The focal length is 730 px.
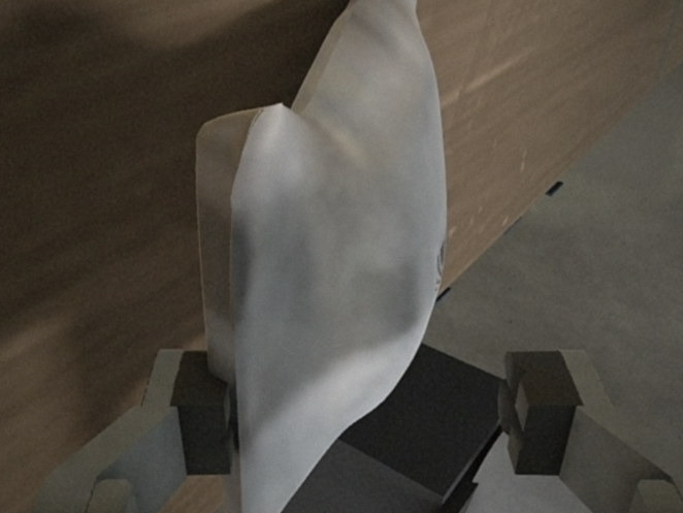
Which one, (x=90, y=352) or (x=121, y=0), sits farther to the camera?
(x=90, y=352)

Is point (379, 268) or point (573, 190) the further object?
point (573, 190)

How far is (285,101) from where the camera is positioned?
21.4 centimetres

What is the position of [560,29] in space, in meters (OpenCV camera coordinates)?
(0.118, -0.122, 0.397)

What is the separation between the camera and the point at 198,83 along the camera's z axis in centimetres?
18.2

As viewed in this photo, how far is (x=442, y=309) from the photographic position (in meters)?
1.239

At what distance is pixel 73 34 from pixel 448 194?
0.222m

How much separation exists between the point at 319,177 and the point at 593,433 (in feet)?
0.214

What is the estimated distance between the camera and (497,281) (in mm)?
1149

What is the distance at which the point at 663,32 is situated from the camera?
616 millimetres

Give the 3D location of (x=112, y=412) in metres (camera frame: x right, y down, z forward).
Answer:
(-0.062, 0.042, 0.197)

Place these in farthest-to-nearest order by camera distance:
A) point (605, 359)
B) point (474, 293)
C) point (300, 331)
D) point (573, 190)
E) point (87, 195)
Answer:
point (474, 293), point (605, 359), point (573, 190), point (87, 195), point (300, 331)

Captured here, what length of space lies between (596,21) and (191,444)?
405 millimetres

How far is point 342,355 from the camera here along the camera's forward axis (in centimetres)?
15.7

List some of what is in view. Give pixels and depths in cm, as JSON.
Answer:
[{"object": "white package", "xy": [342, 230], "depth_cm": 14.3}]

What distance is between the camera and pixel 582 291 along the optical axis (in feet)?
3.513

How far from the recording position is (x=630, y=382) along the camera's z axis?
108.8 centimetres

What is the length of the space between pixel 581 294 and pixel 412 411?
1.834 ft
